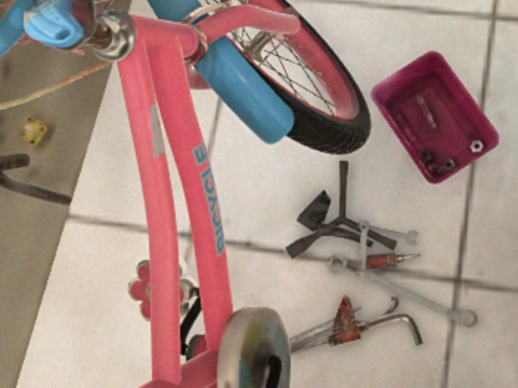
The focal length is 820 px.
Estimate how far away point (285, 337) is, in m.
1.098
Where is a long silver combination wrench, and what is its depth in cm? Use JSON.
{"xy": [402, 291], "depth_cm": 128.4}
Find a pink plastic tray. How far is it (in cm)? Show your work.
Pixel: (433, 108)
Endpoints: (402, 68), (467, 165)
Size in the image = √((467 - 402)² + (165 - 68)²) = 117 px
Physical size ≈ 19.0 cm
Distance = focal length × physical size / size in the image = 820 × 19.0 / 117 = 133.2 cm
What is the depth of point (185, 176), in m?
0.957
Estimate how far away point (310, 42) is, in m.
1.380
